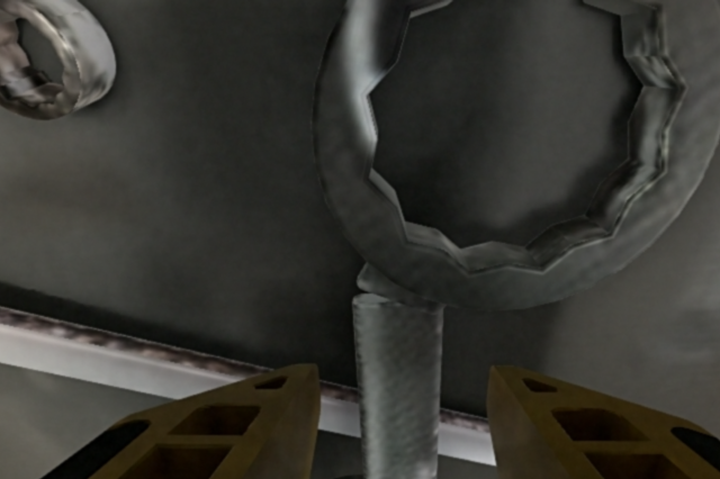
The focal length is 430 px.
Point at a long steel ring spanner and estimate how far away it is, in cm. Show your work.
Position in the image: (135, 364)
Opposite edges: (104, 384), (116, 332)
Size in the image = √((116 - 104)² + (384 - 332)²) = 53 px
Real size ≈ 1.4 cm
Distance = focal length × real size / size in the image = 430 × 1.4 / 53 = 11.4 cm
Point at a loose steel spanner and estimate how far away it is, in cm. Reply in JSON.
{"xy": [397, 353], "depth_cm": 10.3}
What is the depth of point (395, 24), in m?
0.061
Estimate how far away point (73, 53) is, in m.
0.069
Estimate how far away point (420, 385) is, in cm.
10.8
